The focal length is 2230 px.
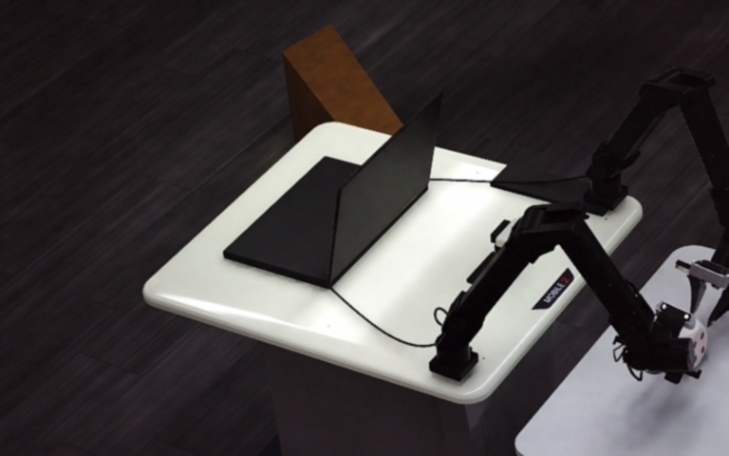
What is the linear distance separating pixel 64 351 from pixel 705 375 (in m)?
1.96

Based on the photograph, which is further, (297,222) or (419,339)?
(297,222)

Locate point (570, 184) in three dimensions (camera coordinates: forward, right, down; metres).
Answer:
(4.577, 0.423, -0.088)

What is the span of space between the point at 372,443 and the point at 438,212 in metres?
0.51

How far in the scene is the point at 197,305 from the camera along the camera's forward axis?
4.40m

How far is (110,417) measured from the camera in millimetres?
5331

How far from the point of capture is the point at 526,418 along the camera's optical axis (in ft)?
15.09

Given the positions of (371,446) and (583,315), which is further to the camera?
(583,315)

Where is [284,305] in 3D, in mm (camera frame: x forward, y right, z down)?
(4364, -157, 151)

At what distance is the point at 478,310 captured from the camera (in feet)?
13.13

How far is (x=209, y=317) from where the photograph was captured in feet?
14.36

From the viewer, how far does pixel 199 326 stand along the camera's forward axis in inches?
220.18

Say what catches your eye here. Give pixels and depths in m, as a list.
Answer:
- laptop [336, 217]: 4.256 m

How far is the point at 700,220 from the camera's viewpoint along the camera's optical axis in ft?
18.82

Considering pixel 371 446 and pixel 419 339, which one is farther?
pixel 371 446

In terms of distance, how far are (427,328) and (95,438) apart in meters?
1.30

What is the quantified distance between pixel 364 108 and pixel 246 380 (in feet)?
2.72

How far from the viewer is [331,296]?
14.337ft
